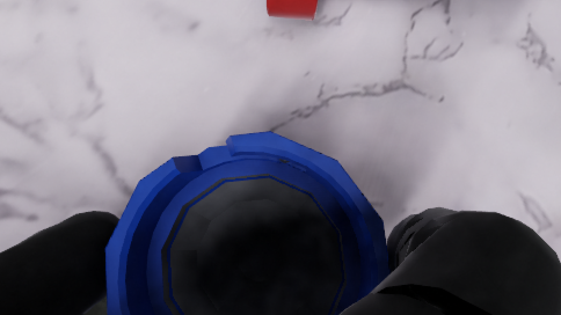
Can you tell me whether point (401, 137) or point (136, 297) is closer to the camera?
Point (136, 297)
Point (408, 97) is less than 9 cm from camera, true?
No
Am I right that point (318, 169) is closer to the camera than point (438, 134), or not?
Yes
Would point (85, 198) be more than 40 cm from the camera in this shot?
No
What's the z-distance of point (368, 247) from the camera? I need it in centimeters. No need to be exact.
9 cm
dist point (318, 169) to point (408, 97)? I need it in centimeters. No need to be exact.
9 cm
